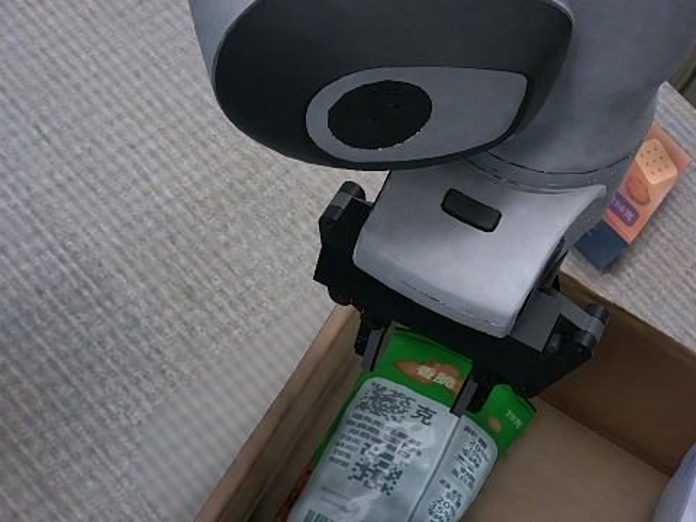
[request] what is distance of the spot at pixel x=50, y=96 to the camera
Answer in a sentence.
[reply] The spot at pixel x=50, y=96 sits about 883 millimetres away.
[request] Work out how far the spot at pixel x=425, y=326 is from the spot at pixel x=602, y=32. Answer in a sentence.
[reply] It comes to 141 millimetres.
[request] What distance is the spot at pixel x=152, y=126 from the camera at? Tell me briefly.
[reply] 892 millimetres, roughly.
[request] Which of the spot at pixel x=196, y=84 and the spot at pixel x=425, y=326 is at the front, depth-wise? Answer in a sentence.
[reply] That's the spot at pixel x=425, y=326.
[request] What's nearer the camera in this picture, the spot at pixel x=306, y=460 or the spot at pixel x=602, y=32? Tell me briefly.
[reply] Going with the spot at pixel x=602, y=32.
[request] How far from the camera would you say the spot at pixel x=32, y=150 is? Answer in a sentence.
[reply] That's 859 millimetres.
